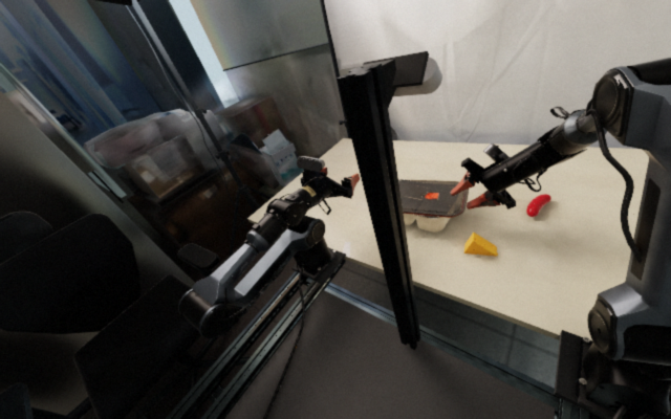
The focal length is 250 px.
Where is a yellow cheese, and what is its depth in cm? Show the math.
Position in the image: (476, 243)
Endpoints: (466, 242), (494, 245)
Size in pixels = sqrt((494 - 466)**2 + (245 - 242)**2) = 28 px
True size ~ 6.7 cm
Depth = focal length * true size / size in pixels = 250 * 6.7 / 28 = 59.8 cm
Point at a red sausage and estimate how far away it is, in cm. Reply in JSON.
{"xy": [531, 210], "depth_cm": 66.1}
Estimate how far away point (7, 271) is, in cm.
92.2
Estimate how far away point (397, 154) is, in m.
1.125
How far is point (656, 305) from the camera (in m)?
0.276
